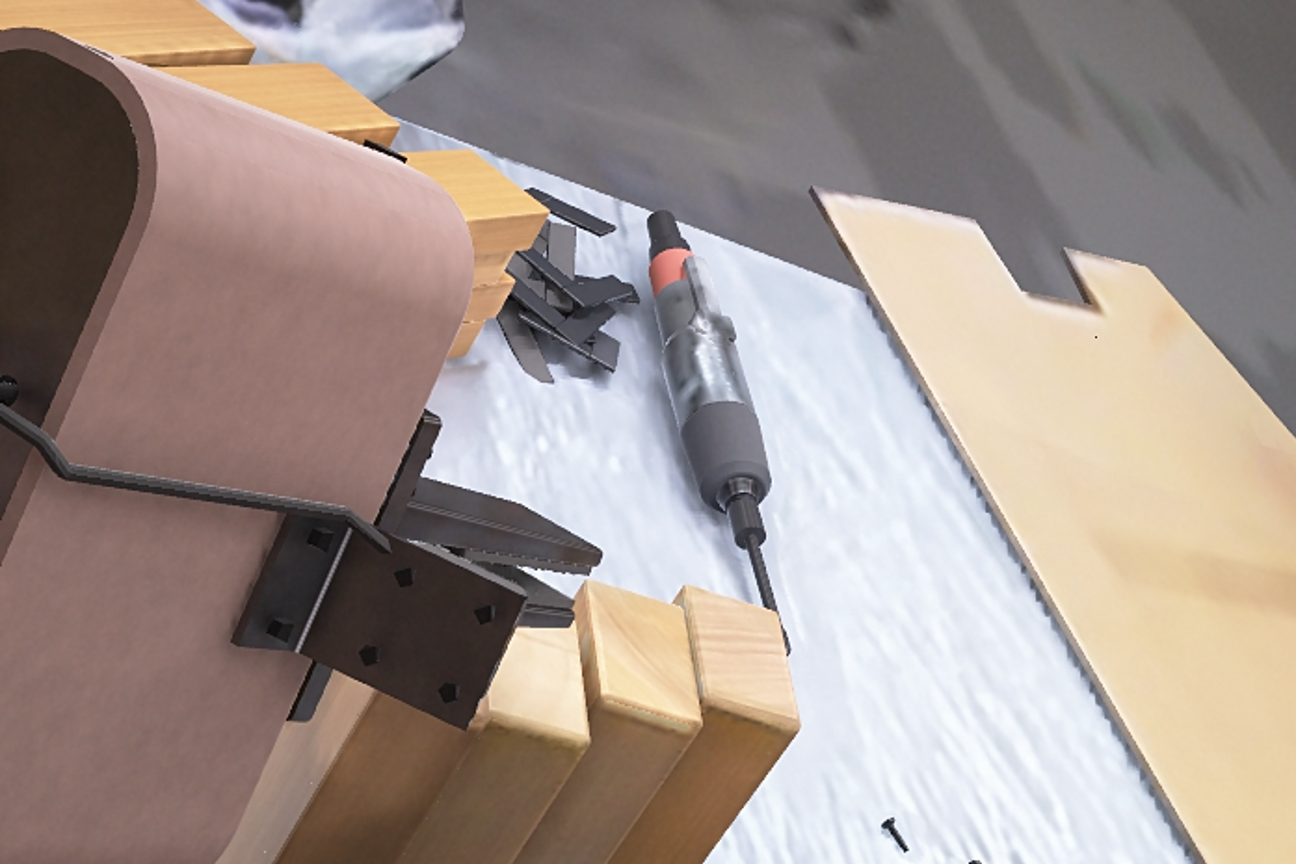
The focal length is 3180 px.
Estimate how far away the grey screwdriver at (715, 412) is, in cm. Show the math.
Actual size ≈ 4.3 cm
Endpoints: (676, 423), (752, 403)
Size in pixels = √((752 − 676)² + (423 − 403)²) = 79 px
Distance from the camera = focal length × actual size / size in pixels = 3180 × 4.3 / 79 = 173.1 cm
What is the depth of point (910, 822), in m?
1.584
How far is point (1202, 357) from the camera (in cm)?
212.3
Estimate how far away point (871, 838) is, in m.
1.557
